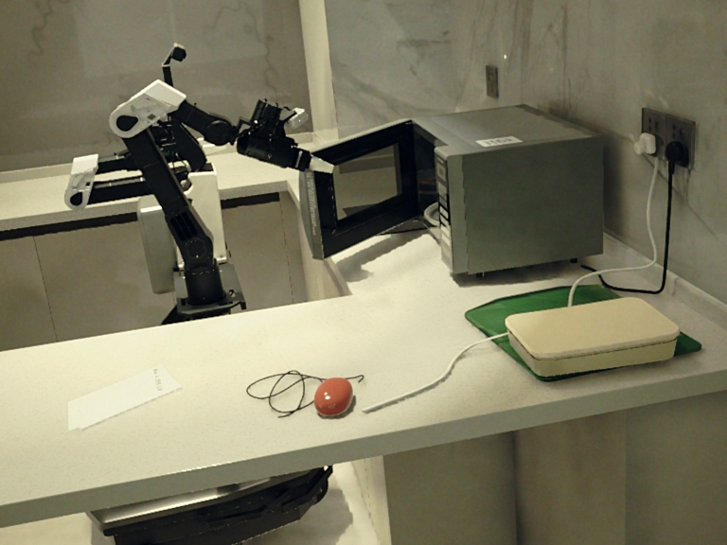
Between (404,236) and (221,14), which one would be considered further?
(221,14)

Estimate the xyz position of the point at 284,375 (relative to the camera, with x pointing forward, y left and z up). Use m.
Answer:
(1.578, 0.139, -0.180)

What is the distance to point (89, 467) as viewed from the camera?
1.36 metres

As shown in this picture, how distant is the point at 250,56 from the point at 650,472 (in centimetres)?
248.6

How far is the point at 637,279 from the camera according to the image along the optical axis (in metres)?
1.88

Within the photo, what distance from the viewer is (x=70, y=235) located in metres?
2.98

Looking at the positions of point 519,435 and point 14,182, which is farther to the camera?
point 14,182

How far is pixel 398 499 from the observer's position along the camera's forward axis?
6.818ft

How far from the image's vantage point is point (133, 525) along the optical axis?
2.22m

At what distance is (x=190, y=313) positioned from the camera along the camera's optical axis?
1.94 m

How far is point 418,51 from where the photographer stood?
2.99 m

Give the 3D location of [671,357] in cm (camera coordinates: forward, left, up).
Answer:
(149.7, -51.3, -14.1)

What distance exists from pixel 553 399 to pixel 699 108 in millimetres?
603

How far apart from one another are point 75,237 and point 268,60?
3.479ft

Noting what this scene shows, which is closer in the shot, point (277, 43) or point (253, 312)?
point (253, 312)

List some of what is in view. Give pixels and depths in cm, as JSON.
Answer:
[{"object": "folded papers", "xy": [148, 383], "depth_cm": 161.2}, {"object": "cream box", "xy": [541, 340], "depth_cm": 150.5}, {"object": "red mouse", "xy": [340, 390], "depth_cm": 145.7}]

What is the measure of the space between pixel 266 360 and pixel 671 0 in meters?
0.99

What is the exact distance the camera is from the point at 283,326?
1818 mm
